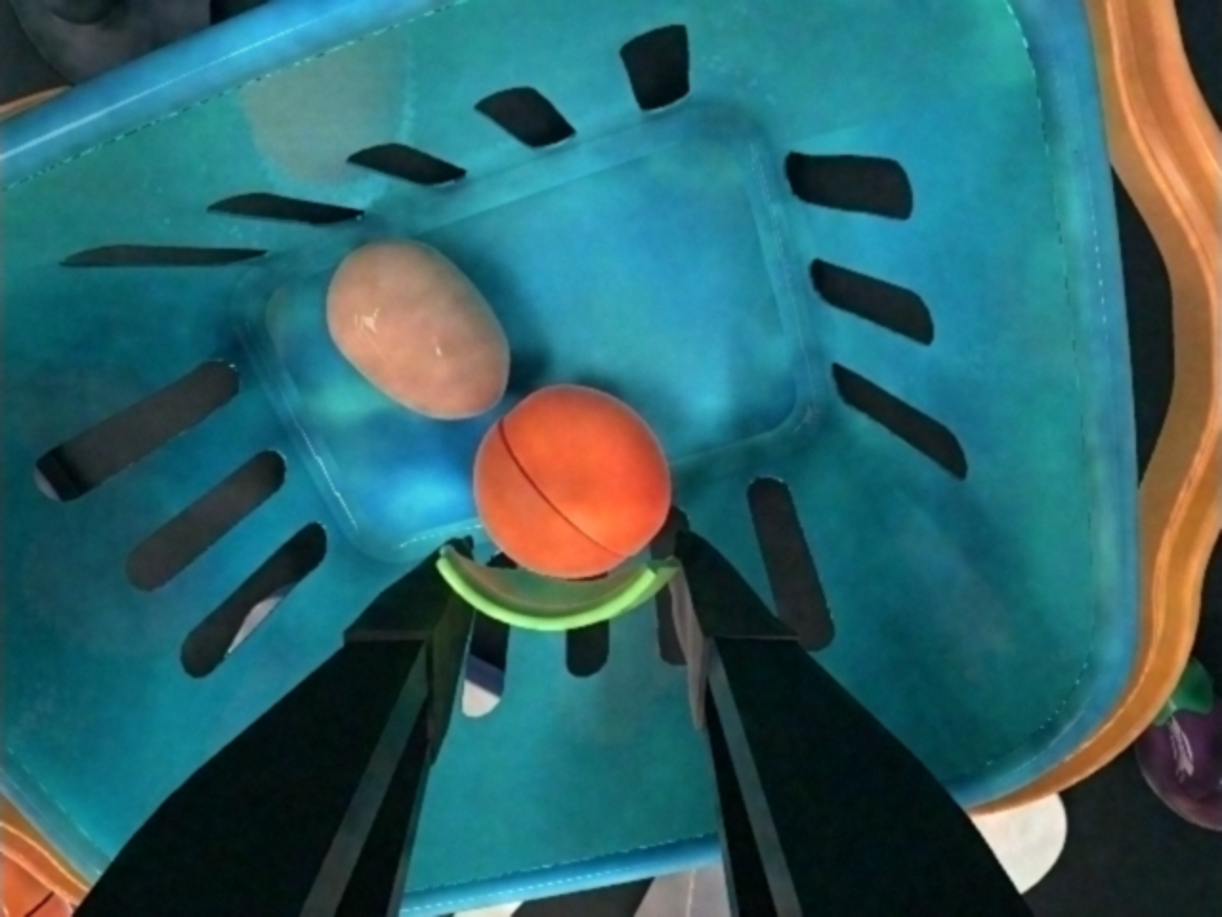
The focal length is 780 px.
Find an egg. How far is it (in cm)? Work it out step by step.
Location: (421, 335)
Edges: (346, 258), (494, 405)
Span in pixels = √((494 - 346)² + (405 - 258)²) = 209 px
True span ≈ 5.8 cm
Distance = focal length · true span / span in pixels = 780 · 5.8 / 209 = 21.6 cm
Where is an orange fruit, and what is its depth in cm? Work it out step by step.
Location: (554, 535)
Edges: (477, 453), (584, 576)
Span in pixels = √((584 - 477)² + (576 - 453)²) = 163 px
True span ≈ 4.8 cm
Distance = focal length · true span / span in pixels = 780 · 4.8 / 163 = 23.0 cm
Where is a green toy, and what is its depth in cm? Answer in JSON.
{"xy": [552, 612], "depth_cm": 9.1}
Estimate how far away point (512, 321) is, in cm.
25.3
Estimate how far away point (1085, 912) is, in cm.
36.2
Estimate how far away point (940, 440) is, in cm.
26.6
